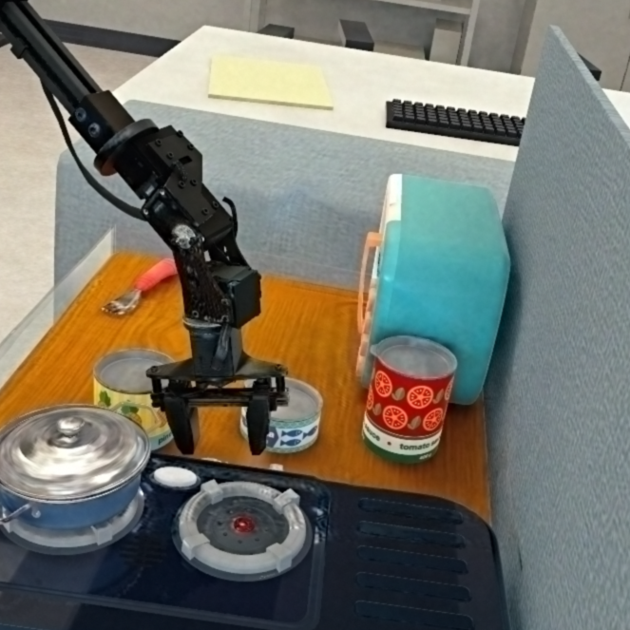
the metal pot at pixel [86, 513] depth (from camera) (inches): 21.3
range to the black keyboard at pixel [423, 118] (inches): 58.0
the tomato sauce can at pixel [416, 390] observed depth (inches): 27.5
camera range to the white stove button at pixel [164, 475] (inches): 24.2
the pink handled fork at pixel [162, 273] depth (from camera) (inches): 37.0
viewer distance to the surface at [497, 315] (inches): 29.3
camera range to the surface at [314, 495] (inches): 24.5
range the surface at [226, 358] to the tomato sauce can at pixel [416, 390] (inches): 6.2
